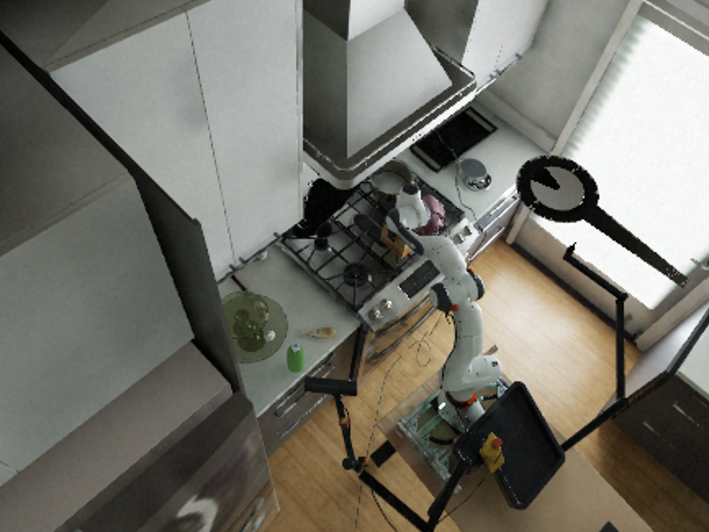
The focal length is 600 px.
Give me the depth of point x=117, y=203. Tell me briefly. 106 cm from the camera.
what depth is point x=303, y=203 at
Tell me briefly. Close to 231 cm.
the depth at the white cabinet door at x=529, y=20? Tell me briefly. About 268 cm.
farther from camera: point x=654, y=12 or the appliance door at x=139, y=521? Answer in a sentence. I think point x=654, y=12.
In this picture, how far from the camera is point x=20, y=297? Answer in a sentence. I'd estimate 105 cm.
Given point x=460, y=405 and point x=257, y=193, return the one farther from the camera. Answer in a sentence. Point x=460, y=405 lies farther out.
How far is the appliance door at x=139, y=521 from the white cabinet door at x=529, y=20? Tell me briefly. Approximately 248 cm.
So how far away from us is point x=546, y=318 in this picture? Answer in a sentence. I'd say 375 cm.
